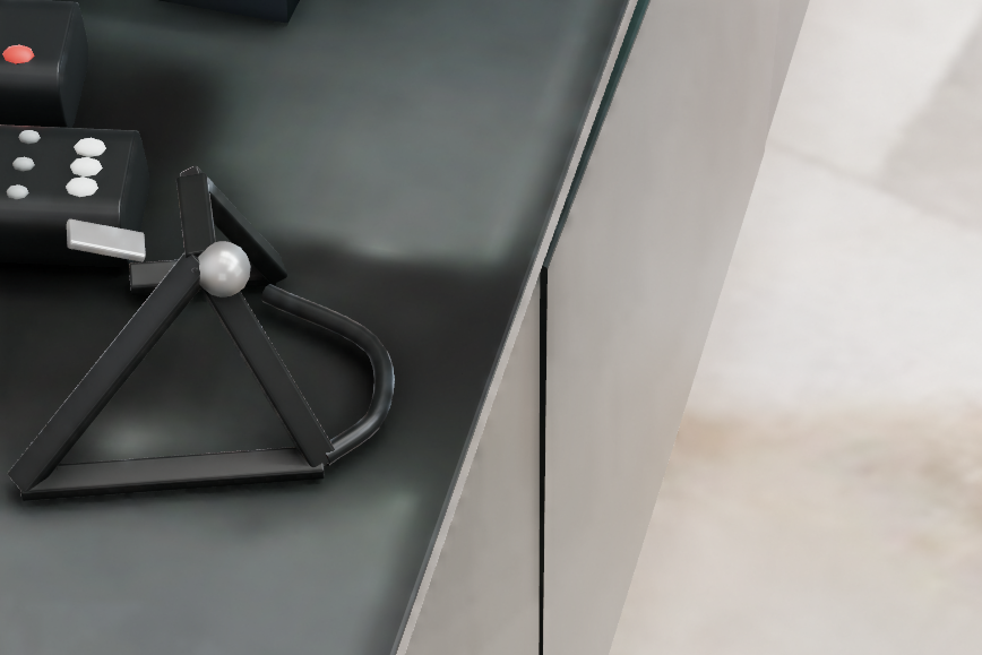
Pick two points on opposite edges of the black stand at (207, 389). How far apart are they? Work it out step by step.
Actual size ≈ 7.4 cm
Opposite edges: (116, 337), (333, 461)
Apparent size = √((333 − 116)² + (461 − 337)²) = 250 px
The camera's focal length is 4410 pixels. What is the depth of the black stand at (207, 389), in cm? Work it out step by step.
Distance = focal length × actual size / apparent size = 4410 × 7.4 / 250 = 130.5 cm
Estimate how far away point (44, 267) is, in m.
1.348
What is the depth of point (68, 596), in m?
1.263
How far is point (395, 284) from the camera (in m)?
1.344
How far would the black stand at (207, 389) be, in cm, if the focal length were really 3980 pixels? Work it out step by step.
Distance = focal length × actual size / apparent size = 3980 × 7.4 / 250 = 117.8 cm
